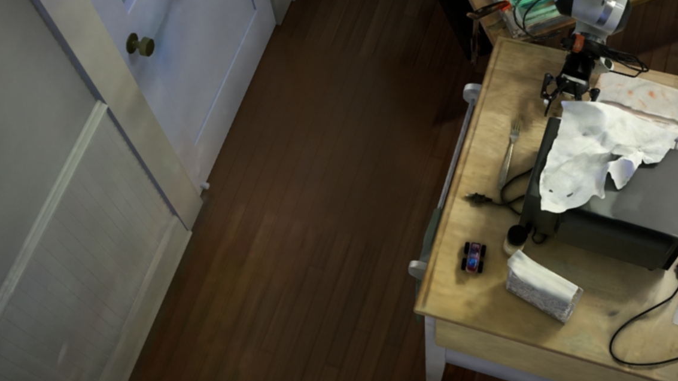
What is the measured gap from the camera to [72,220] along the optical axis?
2373mm

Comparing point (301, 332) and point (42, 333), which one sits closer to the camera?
point (42, 333)

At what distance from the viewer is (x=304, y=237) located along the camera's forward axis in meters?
3.126

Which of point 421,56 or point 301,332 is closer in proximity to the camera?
point 301,332

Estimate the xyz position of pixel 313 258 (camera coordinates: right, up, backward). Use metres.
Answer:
(-0.089, -0.240, -3.089)

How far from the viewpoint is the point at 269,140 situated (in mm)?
3306

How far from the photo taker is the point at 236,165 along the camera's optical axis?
327.2cm

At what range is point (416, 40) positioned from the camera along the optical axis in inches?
135.26

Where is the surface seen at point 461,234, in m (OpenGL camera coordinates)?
(0.297, -0.106, -2.125)

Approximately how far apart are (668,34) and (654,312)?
1695 mm

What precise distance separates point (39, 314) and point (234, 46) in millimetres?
1264

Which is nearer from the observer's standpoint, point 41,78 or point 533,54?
point 41,78

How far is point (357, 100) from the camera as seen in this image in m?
3.346

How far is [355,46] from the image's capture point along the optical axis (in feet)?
11.319

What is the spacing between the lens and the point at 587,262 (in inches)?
81.34

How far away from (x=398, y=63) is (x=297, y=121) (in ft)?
1.504

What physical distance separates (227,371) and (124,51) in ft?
3.775
